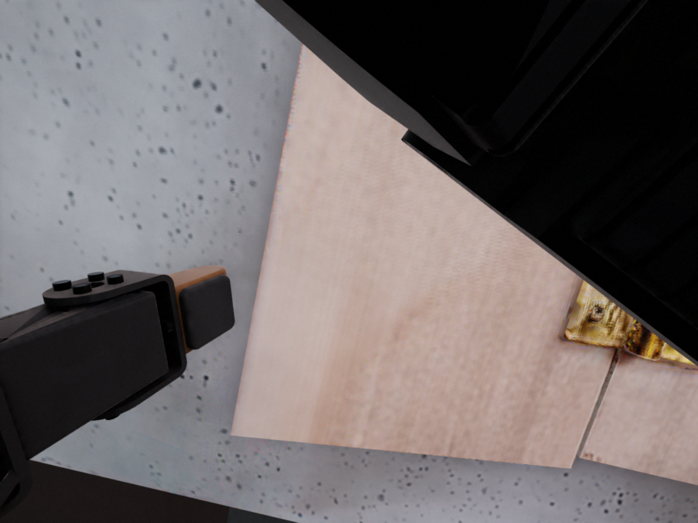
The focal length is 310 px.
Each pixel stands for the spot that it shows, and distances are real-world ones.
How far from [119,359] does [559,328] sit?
0.548ft

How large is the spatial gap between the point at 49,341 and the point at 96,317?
1.0 cm

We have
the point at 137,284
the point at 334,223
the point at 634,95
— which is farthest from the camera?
the point at 334,223

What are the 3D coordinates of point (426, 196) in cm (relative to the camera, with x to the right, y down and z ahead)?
(3.0, -2.5, 11.9)

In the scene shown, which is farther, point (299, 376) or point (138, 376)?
point (299, 376)

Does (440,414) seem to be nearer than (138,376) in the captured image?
No

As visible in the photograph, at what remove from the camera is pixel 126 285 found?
84 mm

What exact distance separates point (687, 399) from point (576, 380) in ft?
0.191

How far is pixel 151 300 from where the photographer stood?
0.298 feet

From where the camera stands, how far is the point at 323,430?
13.3cm

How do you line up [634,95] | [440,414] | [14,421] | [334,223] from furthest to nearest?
[440,414] → [334,223] → [14,421] → [634,95]

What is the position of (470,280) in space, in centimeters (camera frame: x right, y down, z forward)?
(5.1, 0.8, 12.9)

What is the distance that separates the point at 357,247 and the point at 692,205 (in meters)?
0.100

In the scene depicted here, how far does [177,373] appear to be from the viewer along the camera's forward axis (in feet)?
0.335

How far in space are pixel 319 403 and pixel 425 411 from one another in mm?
48

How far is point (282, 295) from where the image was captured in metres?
0.119

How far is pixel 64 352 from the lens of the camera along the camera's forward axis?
0.071 m

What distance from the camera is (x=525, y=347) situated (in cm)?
13.8

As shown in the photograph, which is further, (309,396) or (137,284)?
(309,396)

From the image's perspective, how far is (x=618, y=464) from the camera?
15.6 cm

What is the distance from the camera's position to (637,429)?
152mm

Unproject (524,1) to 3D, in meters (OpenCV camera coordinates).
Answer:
(0.008, -0.012, 0.015)

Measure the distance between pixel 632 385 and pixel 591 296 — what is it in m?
0.057
